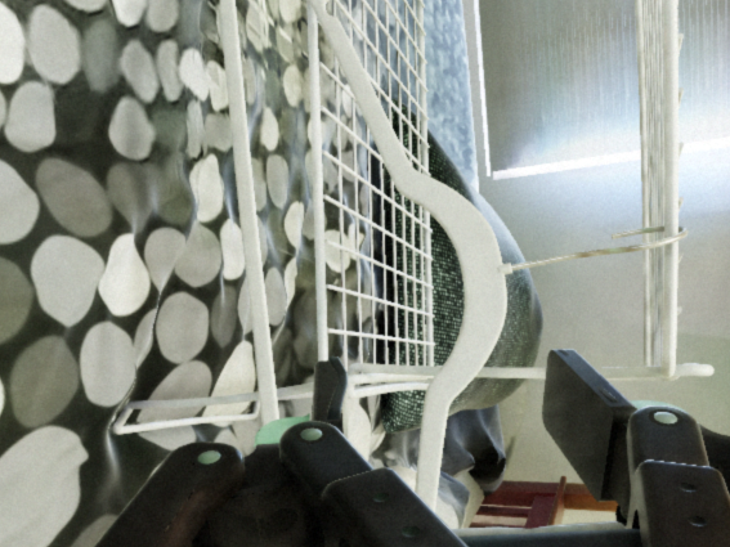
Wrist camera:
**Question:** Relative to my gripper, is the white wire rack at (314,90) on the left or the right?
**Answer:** left

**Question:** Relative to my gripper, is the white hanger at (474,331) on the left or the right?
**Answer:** right

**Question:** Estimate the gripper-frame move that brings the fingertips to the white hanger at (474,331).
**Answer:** right by 4.8 cm, down by 4.5 cm, forward by 16.1 cm

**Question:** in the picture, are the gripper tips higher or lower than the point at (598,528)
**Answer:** higher

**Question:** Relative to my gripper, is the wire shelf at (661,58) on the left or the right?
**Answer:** right

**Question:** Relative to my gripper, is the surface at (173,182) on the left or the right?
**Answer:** left

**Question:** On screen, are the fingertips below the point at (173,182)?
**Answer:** yes

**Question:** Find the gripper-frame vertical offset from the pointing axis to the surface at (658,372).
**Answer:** down by 6.2 cm

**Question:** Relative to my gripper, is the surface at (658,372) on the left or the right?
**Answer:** right

